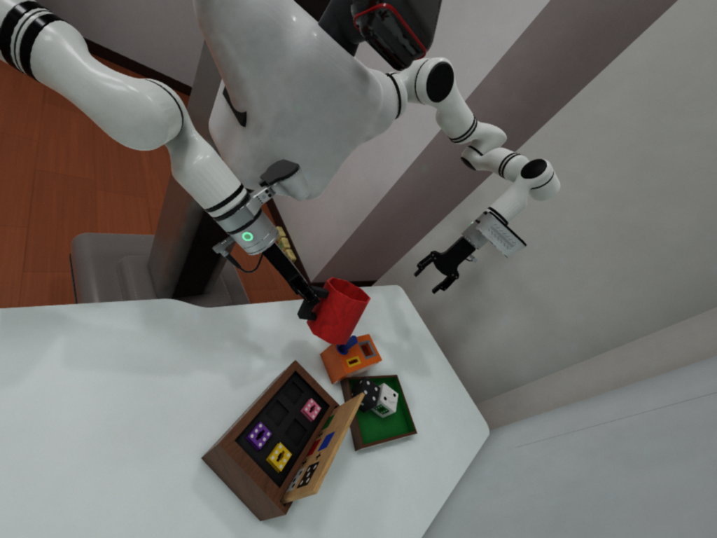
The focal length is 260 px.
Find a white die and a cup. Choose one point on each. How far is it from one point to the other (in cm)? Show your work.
White die: pixel (391, 400), depth ≈ 59.9 cm
Cup: pixel (332, 319), depth ≈ 48.4 cm
Difference in the image plane ≈ 24.2 cm
Depth difference = 59.9 − 48.4 = 11.5 cm
Distance = √(difference in the image plane² + depth difference²) = √(24.2² + 11.5²) = 26.8 cm
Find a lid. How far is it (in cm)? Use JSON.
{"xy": [338, 431], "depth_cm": 37.8}
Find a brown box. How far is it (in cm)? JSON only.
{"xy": [251, 474], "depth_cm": 33.9}
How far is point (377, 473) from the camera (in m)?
0.530
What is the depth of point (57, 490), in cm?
29.5
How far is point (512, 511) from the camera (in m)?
0.444
